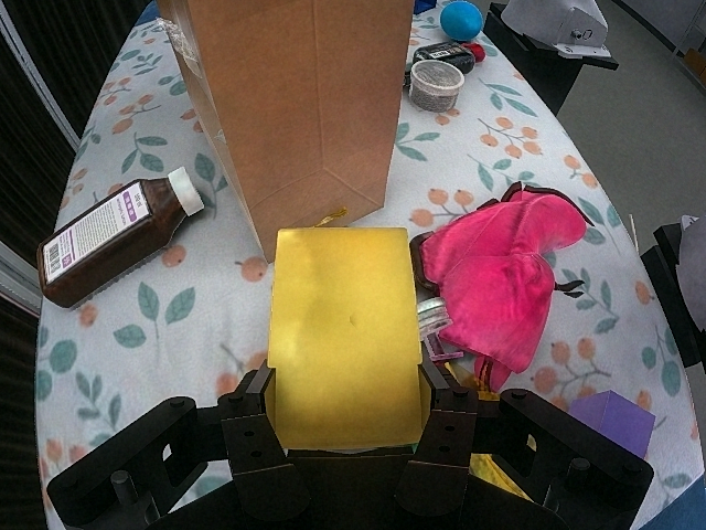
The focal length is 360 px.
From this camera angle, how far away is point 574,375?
9.46 inches

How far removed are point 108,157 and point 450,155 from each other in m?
0.376

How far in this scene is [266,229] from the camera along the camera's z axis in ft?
0.772

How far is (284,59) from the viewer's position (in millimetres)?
144

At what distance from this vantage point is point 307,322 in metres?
0.143

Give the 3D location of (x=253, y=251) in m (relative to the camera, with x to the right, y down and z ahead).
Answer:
(-0.081, -0.011, 0.283)

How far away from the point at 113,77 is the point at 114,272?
36.3cm

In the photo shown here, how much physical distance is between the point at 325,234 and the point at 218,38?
98mm

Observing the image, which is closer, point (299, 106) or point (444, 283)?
point (299, 106)

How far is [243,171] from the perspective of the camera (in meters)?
0.183

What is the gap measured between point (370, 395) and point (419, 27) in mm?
535

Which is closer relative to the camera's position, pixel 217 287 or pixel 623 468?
pixel 623 468

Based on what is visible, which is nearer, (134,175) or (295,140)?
(295,140)

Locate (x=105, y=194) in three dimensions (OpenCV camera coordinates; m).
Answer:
(-0.258, -0.073, 0.308)

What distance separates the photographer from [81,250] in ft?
0.765

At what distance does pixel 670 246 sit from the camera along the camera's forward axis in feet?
0.931

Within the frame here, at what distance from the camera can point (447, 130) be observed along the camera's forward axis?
35.1 centimetres
